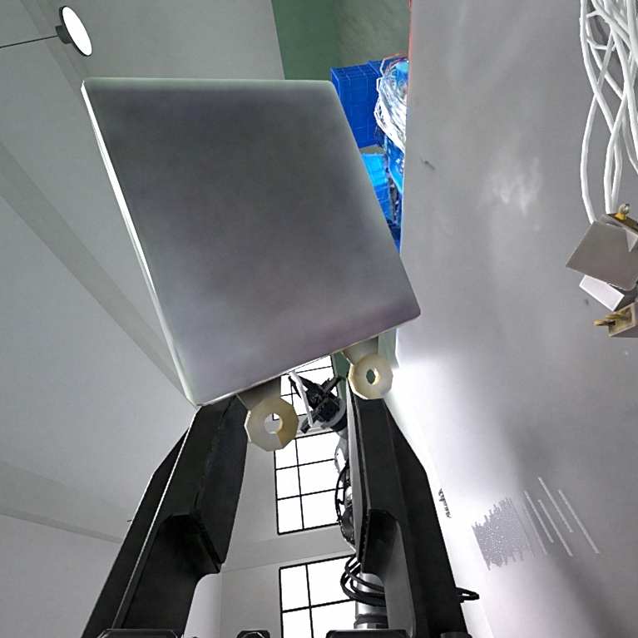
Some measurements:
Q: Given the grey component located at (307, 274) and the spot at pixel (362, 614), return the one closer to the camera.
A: grey component located at (307, 274)
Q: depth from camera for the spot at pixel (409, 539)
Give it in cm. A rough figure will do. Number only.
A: 6
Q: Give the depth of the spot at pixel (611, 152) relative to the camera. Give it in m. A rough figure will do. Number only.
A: 0.20
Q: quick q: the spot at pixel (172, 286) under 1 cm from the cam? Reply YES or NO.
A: NO
